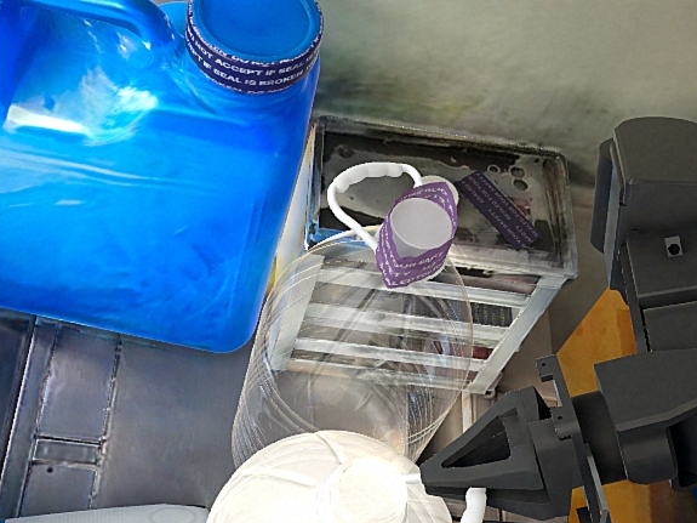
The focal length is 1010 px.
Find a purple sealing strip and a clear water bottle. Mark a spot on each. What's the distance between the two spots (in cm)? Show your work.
Purple sealing strip: at (480, 193), depth ≈ 101.7 cm
Clear water bottle: at (405, 359), depth ≈ 79.5 cm
Gap in the image plane ≈ 17.9 cm
Depth gap = 101.7 − 79.5 = 22.2 cm
Straight-line distance = √(gap in the image plane² + depth gap²) = √(17.9² + 22.2²) = 28.5 cm
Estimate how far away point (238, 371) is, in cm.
113.5
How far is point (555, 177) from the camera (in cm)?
104.9
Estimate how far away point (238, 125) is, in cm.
84.3
